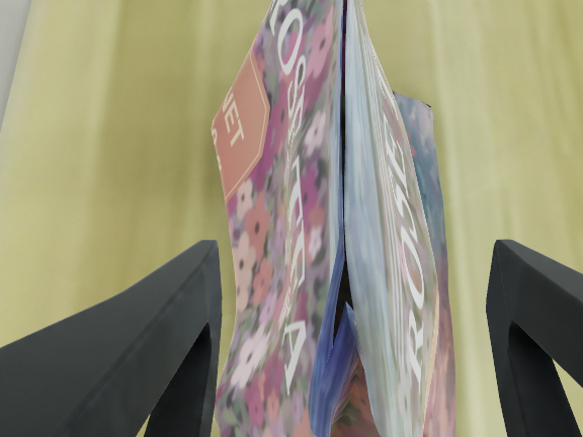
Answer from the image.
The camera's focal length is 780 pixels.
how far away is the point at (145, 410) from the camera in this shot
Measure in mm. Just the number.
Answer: 80
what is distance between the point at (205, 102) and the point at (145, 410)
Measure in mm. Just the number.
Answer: 254
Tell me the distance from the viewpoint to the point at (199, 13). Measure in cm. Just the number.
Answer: 34.8
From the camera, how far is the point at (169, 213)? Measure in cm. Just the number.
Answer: 30.0
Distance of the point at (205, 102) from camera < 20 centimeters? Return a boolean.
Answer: False
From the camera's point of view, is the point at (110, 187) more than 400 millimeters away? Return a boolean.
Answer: False
